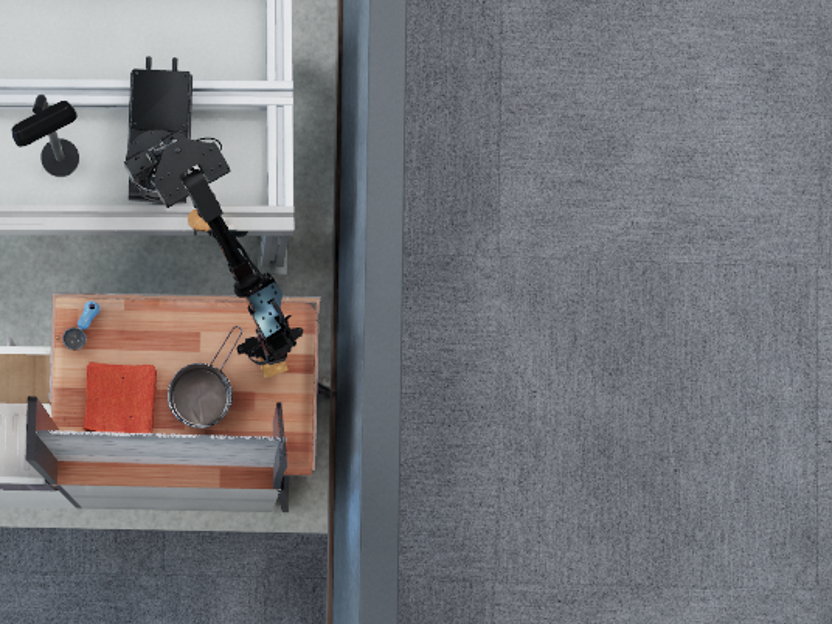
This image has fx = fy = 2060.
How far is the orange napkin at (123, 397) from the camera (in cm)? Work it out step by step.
Physical size: about 10.4 cm
Edge pixels: (87, 395), (155, 400)
Size in pixels = sqrt((155 - 87)^2 + (400 - 395)^2) = 68 px
Depth = focal length * physical size / size in pixels = 2060 * 10.4 / 68 = 315.1 cm
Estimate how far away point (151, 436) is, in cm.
275.3
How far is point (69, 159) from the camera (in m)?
3.230
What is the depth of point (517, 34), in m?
3.846
